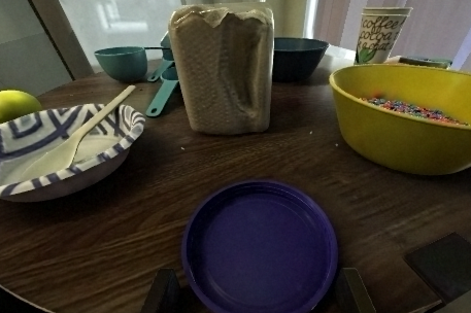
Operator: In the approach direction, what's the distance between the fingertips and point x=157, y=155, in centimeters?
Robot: 11 cm
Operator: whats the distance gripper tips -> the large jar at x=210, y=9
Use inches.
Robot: 8 in
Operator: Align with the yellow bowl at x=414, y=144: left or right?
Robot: right
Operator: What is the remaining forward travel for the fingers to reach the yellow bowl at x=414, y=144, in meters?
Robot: 0.06 m
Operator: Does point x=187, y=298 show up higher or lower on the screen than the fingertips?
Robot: lower
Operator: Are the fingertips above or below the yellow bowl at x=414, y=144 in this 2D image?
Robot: below
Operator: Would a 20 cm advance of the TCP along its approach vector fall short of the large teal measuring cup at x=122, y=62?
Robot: yes
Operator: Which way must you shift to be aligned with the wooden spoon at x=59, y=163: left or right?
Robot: left
